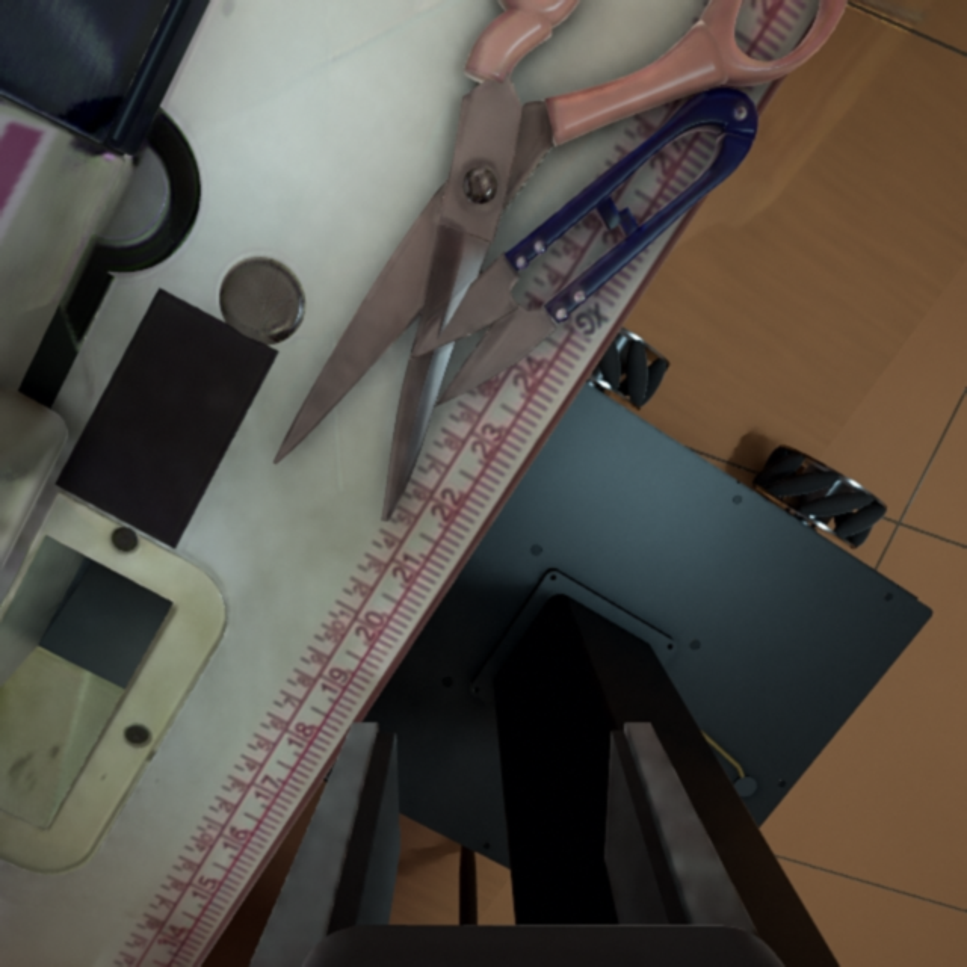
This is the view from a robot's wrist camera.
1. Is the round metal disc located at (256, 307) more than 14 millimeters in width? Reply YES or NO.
YES
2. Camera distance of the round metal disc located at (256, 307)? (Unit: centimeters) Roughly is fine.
Estimated at 21 centimeters.
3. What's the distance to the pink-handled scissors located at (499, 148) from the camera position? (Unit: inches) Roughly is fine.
Roughly 8 inches from the viewpoint.
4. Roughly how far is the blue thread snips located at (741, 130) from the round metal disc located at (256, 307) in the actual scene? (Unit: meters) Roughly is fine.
About 0.15 meters apart.
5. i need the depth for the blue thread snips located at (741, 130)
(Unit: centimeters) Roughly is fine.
Approximately 20 centimeters.
